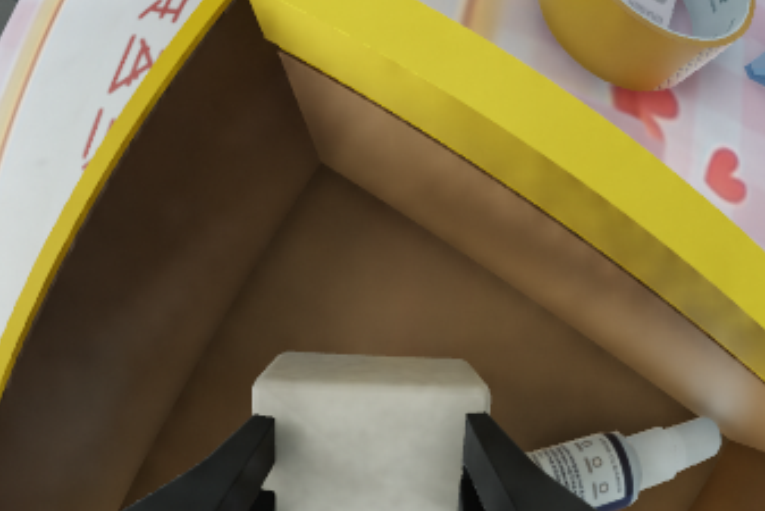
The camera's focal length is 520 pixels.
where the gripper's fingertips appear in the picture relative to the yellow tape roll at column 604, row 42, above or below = below
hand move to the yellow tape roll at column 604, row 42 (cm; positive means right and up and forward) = (8.4, 7.8, 10.8)
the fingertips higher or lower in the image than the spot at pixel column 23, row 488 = higher
